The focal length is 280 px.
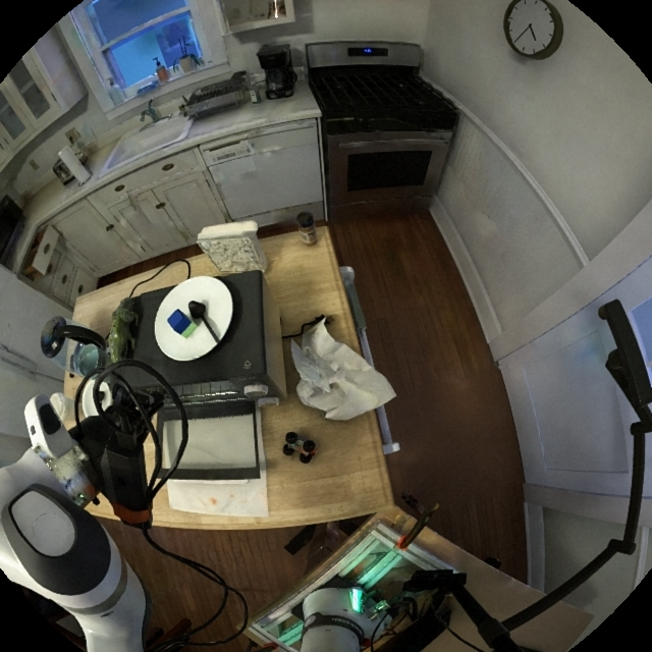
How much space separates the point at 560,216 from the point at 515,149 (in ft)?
1.33

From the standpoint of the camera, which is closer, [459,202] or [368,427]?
[368,427]

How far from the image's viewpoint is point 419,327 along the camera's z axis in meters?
1.63

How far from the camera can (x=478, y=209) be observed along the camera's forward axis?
1390mm

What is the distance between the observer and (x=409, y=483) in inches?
51.33

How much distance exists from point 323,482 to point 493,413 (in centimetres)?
132.3

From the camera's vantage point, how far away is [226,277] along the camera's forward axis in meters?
0.53

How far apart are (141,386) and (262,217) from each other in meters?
1.62

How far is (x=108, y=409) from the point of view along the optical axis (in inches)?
10.29

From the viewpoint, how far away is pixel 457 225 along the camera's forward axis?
5.504 feet

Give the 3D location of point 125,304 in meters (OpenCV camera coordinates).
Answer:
(-0.419, -0.046, 0.481)

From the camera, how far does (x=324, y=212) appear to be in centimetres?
191.8

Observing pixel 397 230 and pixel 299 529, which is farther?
pixel 397 230

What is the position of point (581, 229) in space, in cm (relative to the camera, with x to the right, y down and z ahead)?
(98.0, -37.0, 71.0)

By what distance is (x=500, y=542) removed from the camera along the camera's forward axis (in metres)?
1.09

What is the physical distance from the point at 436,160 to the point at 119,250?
2329 millimetres

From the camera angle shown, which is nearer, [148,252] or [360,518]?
[360,518]

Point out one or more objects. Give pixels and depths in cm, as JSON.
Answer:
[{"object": "dish rack", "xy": [216, 100], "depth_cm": 113.1}, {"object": "crumpled white paper towel", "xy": [346, 373], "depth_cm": 61.5}, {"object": "white cupboard door", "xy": [91, 237], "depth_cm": 147.1}]
